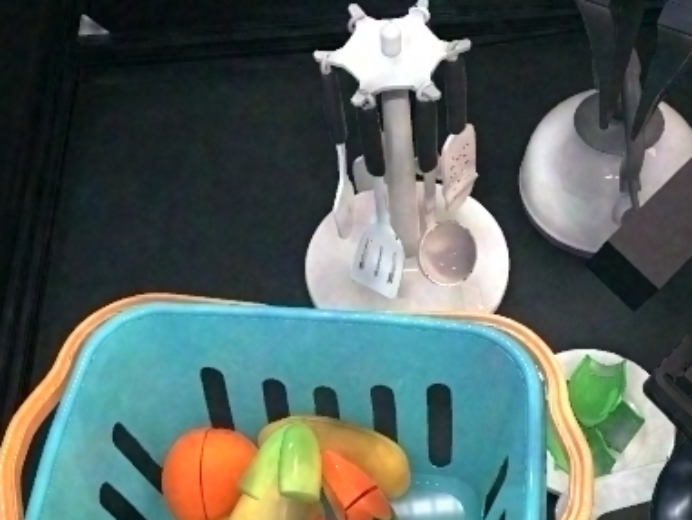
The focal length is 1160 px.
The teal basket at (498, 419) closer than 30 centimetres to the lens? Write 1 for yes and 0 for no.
0
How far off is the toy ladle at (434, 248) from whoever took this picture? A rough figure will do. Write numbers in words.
seventy-two centimetres
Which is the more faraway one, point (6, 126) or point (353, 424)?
point (6, 126)
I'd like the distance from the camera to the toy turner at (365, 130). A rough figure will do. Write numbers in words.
sixty-one centimetres
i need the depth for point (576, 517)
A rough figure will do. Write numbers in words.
fifty-three centimetres
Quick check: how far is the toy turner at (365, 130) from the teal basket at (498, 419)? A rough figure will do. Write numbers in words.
seventeen centimetres
